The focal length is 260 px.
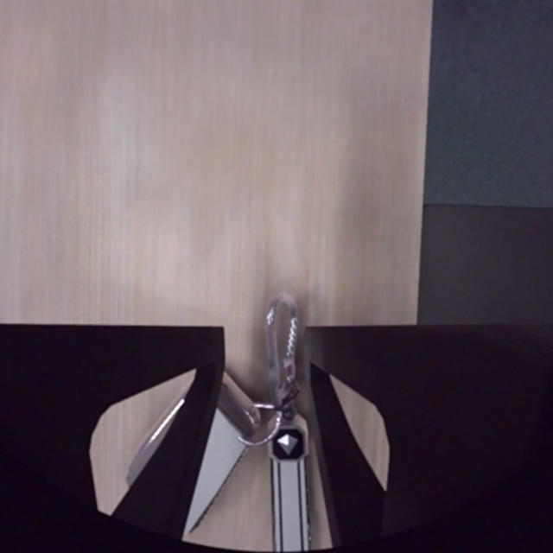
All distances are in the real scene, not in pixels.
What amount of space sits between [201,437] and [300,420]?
6.7 centimetres

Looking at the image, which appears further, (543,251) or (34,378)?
(543,251)

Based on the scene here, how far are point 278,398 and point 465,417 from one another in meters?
0.10

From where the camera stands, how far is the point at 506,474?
14 mm

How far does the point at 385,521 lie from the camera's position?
0.095 ft

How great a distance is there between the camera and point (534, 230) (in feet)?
1.50

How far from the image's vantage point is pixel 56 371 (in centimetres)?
2.4

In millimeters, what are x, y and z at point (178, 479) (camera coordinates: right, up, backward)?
(-20, -42, -54)

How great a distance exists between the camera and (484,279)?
18.15 inches

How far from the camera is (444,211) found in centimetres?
45.9

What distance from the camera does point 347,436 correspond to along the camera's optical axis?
0.06 metres

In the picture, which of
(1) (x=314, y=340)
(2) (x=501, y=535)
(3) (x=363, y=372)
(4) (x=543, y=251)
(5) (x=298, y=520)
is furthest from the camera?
(4) (x=543, y=251)

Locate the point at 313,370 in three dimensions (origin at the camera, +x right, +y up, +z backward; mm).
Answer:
(11, -27, -75)

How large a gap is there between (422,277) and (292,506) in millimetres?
443

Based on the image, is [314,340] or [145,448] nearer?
[314,340]

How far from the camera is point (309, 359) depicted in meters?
0.07

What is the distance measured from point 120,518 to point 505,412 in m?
0.07
